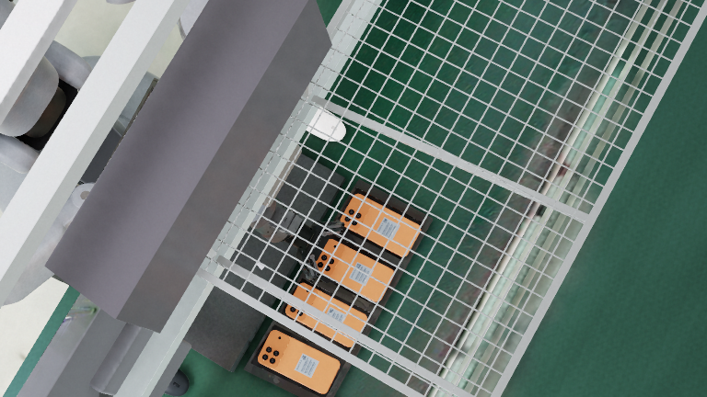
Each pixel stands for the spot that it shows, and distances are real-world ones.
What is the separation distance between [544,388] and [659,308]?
28.6 centimetres

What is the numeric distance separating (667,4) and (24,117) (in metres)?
1.37

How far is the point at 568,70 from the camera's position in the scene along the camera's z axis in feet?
7.73

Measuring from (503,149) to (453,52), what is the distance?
244 mm

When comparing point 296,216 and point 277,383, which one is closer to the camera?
point 296,216

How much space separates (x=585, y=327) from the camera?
7.334ft

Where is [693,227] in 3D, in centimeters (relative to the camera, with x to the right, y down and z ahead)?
(70.1, 6.0, 225.5)

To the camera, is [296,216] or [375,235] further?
[375,235]

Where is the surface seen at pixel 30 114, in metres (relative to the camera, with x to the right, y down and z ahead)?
(-0.637, -0.166, 2.159)

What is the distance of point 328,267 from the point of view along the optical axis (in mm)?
2292

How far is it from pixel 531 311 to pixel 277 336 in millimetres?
528

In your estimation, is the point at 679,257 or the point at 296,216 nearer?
the point at 296,216

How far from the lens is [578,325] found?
2.24 m

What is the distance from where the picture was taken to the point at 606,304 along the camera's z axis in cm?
224.1

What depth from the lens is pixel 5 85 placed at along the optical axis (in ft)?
4.12

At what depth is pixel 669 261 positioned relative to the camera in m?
2.25

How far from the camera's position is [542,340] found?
88.17 inches
